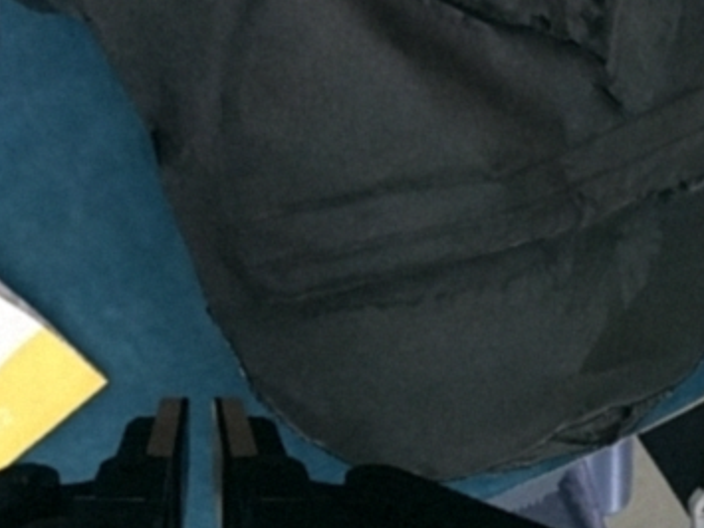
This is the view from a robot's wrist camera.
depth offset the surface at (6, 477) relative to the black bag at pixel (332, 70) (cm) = -13.8
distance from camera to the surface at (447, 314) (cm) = 30.6
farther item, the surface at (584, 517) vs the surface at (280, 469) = surface at (584, 517)
